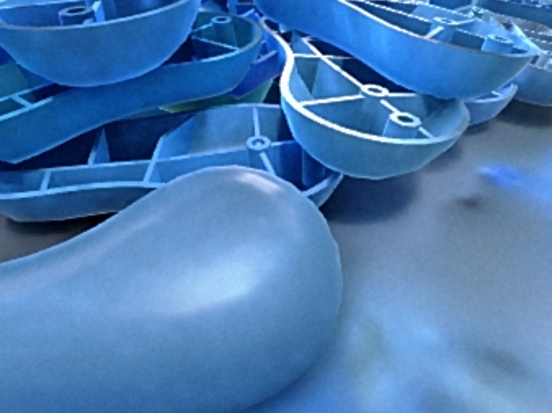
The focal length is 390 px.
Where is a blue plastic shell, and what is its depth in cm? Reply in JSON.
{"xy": [422, 30], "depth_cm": 8.8}
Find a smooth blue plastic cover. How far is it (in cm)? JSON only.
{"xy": [152, 337], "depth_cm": 4.7}
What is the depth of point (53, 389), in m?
0.046
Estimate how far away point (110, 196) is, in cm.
7.4
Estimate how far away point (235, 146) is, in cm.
9.8
